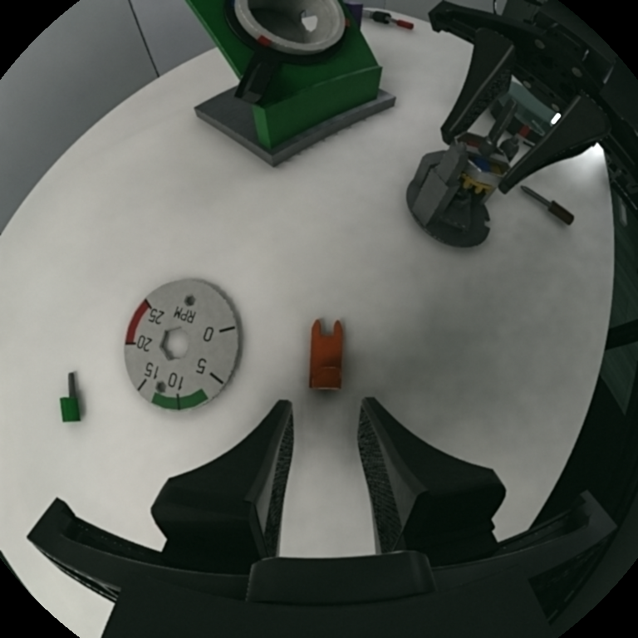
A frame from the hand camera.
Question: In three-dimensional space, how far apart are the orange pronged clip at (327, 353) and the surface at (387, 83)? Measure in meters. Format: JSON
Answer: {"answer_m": 0.293}

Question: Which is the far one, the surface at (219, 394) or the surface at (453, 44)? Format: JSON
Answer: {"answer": "surface at (453, 44)"}

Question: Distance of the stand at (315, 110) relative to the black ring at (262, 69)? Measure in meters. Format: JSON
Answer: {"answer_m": 0.059}

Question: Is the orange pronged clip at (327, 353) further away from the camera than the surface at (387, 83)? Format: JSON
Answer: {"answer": false}

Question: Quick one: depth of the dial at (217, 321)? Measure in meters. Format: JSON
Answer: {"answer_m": 0.141}

